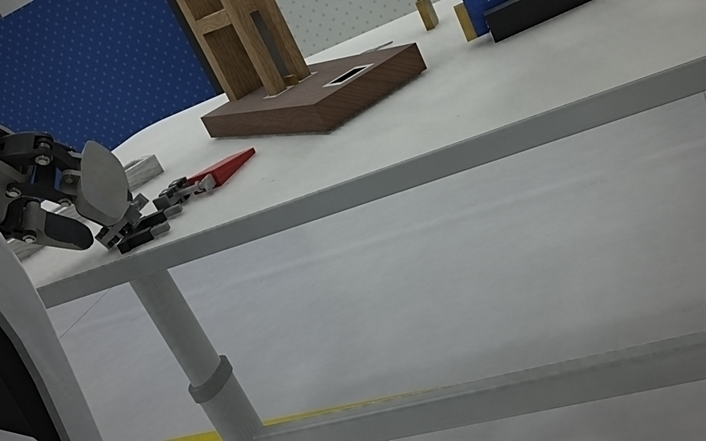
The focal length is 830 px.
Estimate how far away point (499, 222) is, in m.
1.91
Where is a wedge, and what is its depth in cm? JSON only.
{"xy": [225, 170], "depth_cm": 66.3}
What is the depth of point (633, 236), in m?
1.58
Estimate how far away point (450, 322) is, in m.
1.60
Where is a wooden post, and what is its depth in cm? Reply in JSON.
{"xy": [274, 85], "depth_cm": 76.6}
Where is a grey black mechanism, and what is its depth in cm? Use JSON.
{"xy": [176, 188], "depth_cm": 65.5}
